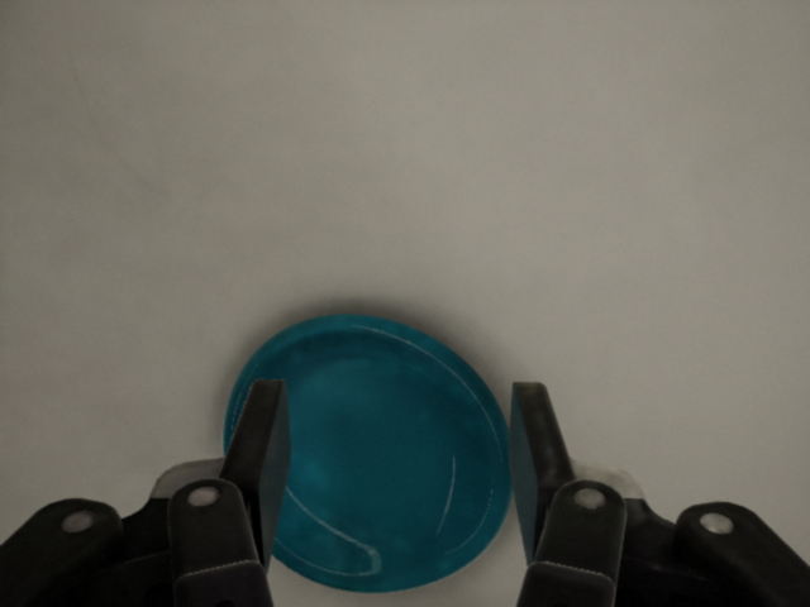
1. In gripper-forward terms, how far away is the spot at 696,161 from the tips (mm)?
Roughly 74 mm ahead of the tips.
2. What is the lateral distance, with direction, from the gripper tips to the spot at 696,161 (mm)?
83 mm right.
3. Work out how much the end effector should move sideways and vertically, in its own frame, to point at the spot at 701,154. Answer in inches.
Shift 3.3 in right and 1.5 in up.
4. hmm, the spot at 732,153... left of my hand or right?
For the spot at 732,153, it's right.
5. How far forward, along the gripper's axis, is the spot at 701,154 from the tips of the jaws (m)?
0.073 m ahead.
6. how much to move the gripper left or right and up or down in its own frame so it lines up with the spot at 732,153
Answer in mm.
Move the gripper 92 mm right and 39 mm up.
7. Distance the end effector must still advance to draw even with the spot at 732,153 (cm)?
Approximately 7.2 cm.
